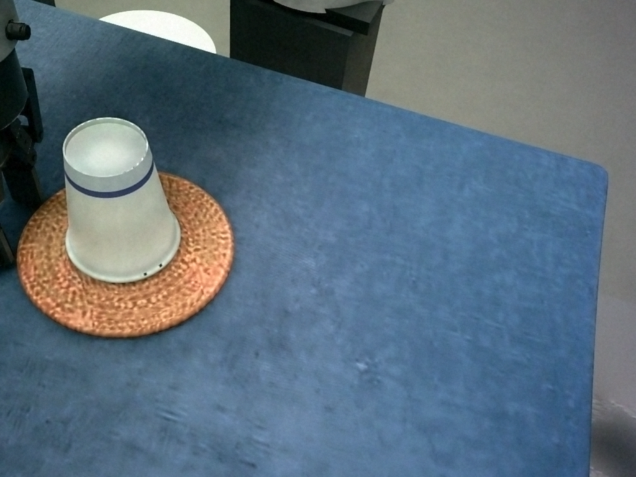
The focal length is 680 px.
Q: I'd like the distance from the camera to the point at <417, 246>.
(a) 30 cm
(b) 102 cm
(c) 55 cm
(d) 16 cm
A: c
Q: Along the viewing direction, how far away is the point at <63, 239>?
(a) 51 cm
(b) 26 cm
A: a
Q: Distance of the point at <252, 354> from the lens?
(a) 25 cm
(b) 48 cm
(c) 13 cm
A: b
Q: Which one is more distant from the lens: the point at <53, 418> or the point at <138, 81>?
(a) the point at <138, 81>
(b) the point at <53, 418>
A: a
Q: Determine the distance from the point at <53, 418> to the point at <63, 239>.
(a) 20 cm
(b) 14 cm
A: b
